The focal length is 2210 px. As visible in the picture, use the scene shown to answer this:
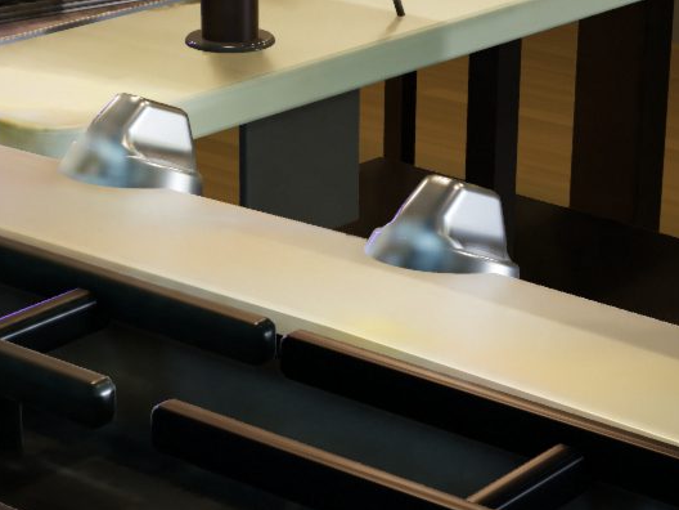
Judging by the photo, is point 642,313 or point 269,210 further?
point 642,313

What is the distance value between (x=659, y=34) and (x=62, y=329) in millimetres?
1500

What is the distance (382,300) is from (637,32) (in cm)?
146.6

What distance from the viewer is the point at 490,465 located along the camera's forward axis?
1.817 ft

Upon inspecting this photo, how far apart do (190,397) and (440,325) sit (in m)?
0.073

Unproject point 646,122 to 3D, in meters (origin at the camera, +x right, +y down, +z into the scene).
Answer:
(0.287, -0.123, 2.069)

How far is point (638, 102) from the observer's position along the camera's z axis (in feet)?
6.748

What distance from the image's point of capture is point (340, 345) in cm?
57.2

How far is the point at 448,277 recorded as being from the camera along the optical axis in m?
0.630

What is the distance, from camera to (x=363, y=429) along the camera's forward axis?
1.895 feet

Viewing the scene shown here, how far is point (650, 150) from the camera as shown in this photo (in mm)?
2085

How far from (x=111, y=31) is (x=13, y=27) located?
4.5cm

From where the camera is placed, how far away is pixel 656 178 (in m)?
2.106

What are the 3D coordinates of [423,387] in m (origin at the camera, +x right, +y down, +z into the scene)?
(0.021, 0.033, 0.552)

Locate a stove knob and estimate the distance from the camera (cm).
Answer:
(147, 141), 72.4 cm

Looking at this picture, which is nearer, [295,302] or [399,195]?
[295,302]

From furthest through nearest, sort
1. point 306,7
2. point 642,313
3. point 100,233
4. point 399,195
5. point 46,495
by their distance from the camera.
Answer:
point 399,195 > point 642,313 > point 306,7 > point 100,233 > point 46,495

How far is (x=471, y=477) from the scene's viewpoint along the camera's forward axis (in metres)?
0.556
